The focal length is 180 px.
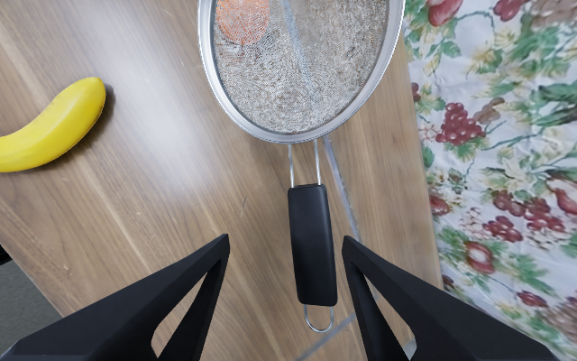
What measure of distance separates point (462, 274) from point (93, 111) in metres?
0.887

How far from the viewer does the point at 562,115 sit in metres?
0.268

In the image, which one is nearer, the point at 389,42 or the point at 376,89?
the point at 389,42

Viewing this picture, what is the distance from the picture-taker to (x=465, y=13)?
30.7 centimetres

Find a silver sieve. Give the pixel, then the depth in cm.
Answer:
(315,245), 13.2 cm

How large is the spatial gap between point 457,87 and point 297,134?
42.6cm

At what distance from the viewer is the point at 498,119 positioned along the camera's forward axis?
0.327m

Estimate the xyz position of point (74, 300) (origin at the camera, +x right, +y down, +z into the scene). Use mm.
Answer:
(-292, 163, 243)

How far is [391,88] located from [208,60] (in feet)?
1.344

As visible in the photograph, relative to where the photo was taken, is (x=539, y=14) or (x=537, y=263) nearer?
(x=539, y=14)

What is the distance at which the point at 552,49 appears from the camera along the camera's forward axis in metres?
0.251

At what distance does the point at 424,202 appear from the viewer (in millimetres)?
488

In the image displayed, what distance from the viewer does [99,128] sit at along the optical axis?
0.765 ft

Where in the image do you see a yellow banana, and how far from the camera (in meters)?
(82, 105), 0.202 meters

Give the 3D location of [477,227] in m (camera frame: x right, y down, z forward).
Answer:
(0.464, 0.116, 0.438)

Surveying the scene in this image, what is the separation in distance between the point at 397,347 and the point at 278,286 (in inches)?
12.52

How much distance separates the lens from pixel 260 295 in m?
0.342

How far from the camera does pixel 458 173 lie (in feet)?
1.378

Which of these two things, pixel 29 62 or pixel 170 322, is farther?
pixel 170 322
